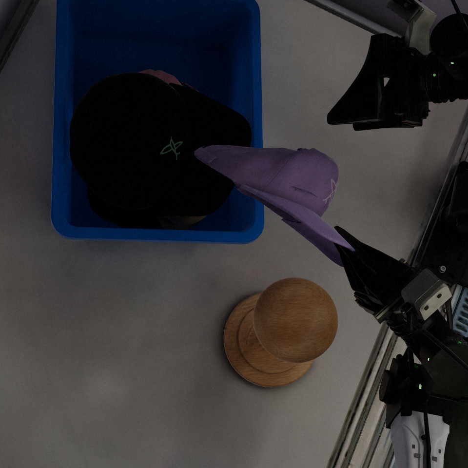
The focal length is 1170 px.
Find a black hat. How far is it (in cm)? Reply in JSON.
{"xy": [146, 173], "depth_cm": 167.4}
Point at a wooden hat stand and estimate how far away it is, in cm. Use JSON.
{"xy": [273, 341], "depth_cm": 160.9}
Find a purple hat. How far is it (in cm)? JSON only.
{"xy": [279, 180], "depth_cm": 142.9}
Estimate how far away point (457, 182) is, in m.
1.795
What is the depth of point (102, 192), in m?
1.711
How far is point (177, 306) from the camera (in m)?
1.797
